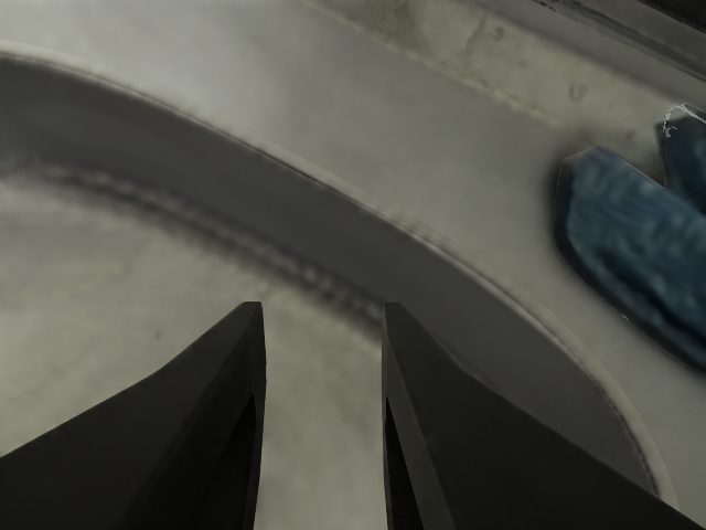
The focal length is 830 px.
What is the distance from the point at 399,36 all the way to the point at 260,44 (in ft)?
0.186

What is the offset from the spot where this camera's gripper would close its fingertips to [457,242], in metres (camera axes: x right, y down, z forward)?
(0.044, -0.020, 0.188)

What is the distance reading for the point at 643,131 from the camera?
32.3 centimetres

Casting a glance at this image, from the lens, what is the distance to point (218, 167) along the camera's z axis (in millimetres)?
354

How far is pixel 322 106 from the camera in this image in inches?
12.97

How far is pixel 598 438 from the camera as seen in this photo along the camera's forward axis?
0.320 metres

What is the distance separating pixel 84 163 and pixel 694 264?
278 millimetres

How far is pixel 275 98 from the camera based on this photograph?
329 mm

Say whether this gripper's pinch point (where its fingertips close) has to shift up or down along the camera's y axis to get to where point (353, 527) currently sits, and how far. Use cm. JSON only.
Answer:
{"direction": "down", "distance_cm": 10.9}

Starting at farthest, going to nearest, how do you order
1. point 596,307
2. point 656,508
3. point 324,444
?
1. point 324,444
2. point 596,307
3. point 656,508

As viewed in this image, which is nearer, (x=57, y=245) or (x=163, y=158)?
(x=163, y=158)

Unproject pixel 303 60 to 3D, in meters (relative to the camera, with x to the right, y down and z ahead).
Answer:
(-0.020, -0.083, 0.335)

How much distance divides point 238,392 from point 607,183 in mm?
244

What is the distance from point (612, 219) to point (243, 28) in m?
0.165

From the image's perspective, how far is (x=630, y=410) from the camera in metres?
0.298

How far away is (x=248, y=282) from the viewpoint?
1.335 ft

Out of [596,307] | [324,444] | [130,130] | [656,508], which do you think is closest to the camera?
[656,508]

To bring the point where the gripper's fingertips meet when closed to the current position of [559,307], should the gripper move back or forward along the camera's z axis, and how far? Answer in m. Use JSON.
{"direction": "forward", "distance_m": 0.182}

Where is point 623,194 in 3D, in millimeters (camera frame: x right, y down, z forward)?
(102, -26, 312)

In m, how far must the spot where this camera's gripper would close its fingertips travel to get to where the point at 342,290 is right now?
0.270

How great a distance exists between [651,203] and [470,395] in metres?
0.250

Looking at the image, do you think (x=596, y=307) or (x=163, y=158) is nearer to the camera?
(x=596, y=307)

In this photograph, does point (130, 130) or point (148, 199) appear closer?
point (130, 130)

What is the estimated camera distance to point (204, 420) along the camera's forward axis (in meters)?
0.083

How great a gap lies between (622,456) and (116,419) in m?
0.266

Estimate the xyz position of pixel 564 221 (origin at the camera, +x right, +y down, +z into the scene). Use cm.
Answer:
(8.0, -1.7, 31.5)

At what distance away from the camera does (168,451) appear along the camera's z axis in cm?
7.0
